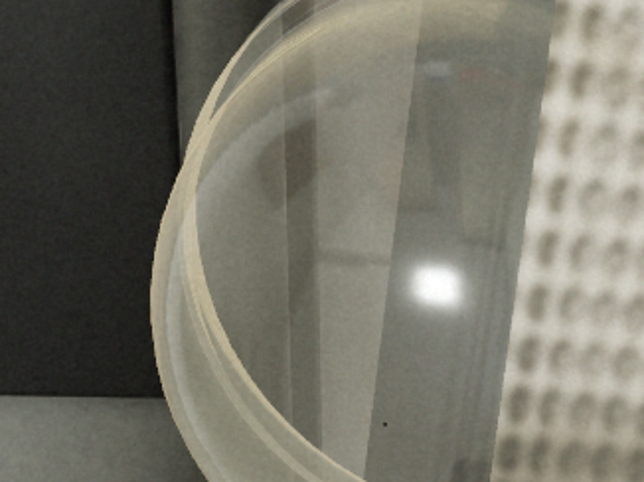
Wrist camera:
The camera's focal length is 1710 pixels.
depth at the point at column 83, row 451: 78.0 cm.
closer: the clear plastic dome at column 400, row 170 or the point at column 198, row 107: The clear plastic dome at column 400, row 170.
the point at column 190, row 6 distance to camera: 70.5 cm.
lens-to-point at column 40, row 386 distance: 76.2 cm.
